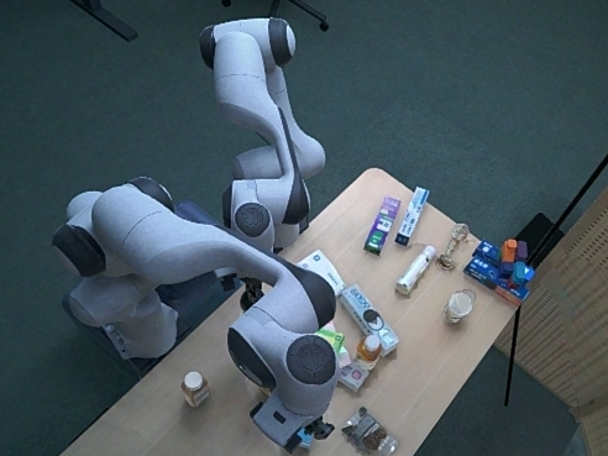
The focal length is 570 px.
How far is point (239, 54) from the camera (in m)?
1.195
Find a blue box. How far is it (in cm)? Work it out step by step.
Pixel: (481, 266)
Opposite edges: (469, 263), (523, 299)
Size in the image = √((523 - 469)² + (299 - 263)²) = 65 px
Real size ≈ 20.6 cm
Distance from the camera = focal length · real size / size in the image = 570 · 20.6 / 65 = 180.6 cm
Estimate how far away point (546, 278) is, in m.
2.056
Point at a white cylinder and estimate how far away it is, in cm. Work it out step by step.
Pixel: (422, 260)
Opposite edges: (399, 291), (427, 253)
Size in the image = √((427 - 399)² + (291 - 253)²) = 47 px
Real size ≈ 16.0 cm
Distance from the camera = focal length · real size / size in the image = 570 · 16.0 / 47 = 194.0 cm
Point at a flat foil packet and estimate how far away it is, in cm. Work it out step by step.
Pixel: (378, 447)
Opposite edges: (350, 417), (389, 454)
Size in the image = √((389 - 350)² + (454 - 417)²) = 54 px
Real size ≈ 14.4 cm
Distance from the camera = focal length · real size / size in the image = 570 · 14.4 / 54 = 152.0 cm
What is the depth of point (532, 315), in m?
2.256
